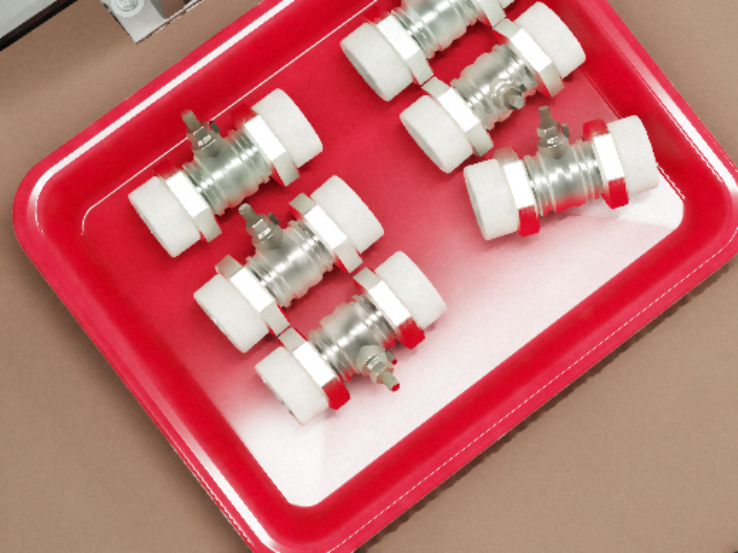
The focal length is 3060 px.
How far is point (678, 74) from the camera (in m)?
1.721
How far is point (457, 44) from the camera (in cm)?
170.5
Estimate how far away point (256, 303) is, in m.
1.620
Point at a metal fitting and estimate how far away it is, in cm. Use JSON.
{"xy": [324, 231], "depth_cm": 163.2}
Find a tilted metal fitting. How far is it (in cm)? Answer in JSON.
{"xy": [555, 165], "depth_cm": 165.8}
